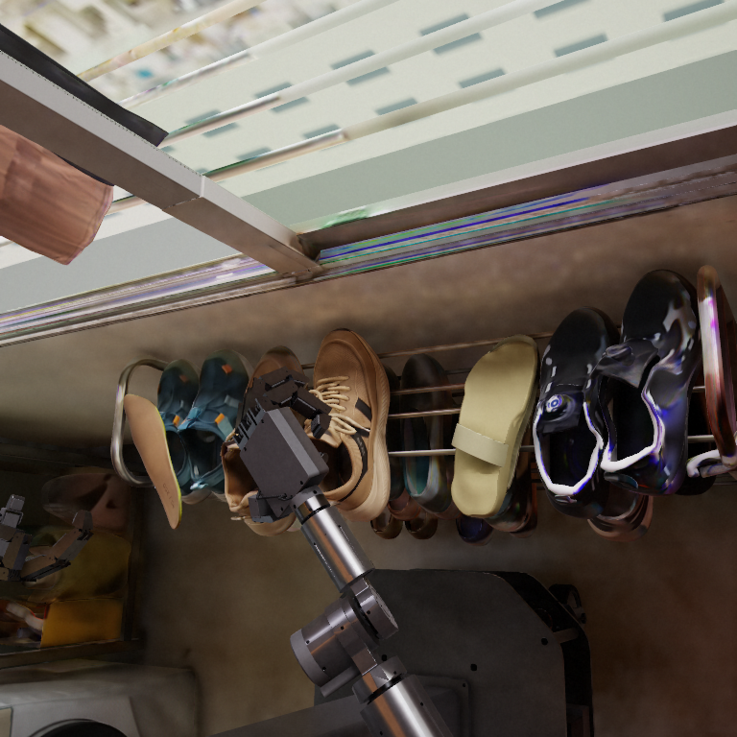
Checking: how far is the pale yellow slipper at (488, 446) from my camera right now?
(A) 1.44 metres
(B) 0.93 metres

(B)

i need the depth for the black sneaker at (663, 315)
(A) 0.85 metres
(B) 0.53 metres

(A)

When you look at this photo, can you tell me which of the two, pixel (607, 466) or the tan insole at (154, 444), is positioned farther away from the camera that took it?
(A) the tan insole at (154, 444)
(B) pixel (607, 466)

(A)

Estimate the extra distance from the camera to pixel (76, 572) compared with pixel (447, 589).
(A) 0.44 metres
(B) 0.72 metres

(B)

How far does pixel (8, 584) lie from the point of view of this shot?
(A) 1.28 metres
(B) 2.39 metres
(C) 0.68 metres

(B)

